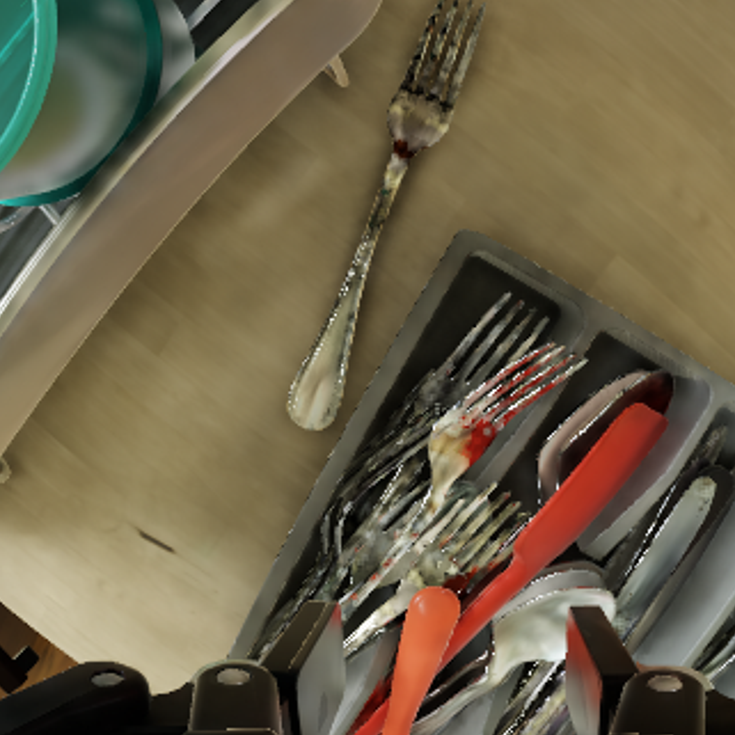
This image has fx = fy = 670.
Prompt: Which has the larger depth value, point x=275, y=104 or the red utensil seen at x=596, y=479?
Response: the red utensil seen at x=596, y=479

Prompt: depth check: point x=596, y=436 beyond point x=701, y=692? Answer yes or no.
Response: yes

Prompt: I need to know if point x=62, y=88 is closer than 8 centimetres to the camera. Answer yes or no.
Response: no

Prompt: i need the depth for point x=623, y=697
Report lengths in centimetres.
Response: approx. 7.7 centimetres

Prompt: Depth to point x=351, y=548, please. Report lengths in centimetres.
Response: approx. 28.7 centimetres

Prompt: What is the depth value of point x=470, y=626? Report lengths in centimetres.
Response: approx. 28.0 centimetres

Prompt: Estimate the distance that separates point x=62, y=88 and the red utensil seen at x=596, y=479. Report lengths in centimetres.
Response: approx. 22.4 centimetres

